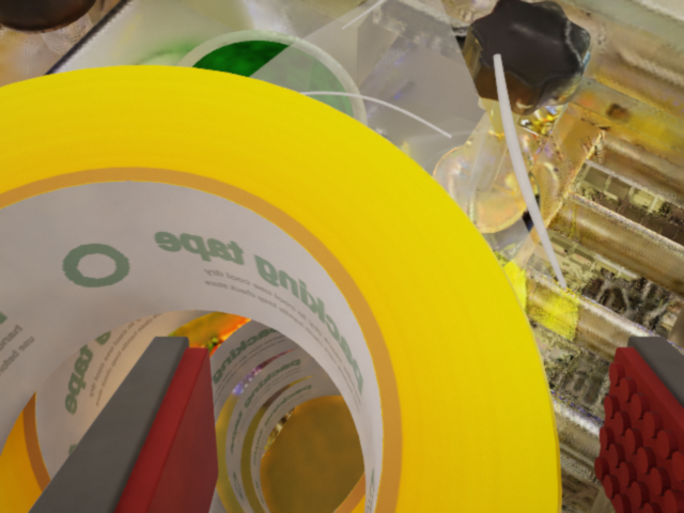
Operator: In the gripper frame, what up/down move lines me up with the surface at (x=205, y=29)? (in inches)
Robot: 1.4 in up
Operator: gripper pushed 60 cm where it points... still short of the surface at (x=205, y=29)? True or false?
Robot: false
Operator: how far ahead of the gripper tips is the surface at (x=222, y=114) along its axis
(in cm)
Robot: ~2.5 cm
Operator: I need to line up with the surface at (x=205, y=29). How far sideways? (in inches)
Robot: 3.2 in to the left
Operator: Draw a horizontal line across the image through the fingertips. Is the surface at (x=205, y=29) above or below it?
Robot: above
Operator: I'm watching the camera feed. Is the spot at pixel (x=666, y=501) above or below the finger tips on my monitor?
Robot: below
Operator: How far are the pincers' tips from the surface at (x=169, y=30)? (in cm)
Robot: ~32.0 cm
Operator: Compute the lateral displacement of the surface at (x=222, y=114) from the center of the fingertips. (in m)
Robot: 0.028 m to the left
